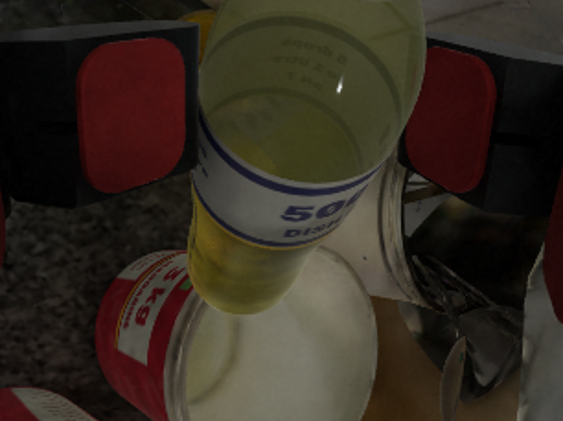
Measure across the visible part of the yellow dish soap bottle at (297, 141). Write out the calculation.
Physical span: about 4.8 cm
Edge pixels: (199, 104), (376, 171)
Span in pixels = sqrt((376 - 199)^2 + (171 - 104)^2) = 189 px
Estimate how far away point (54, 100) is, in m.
0.108
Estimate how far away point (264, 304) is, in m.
0.254
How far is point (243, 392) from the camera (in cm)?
49.0
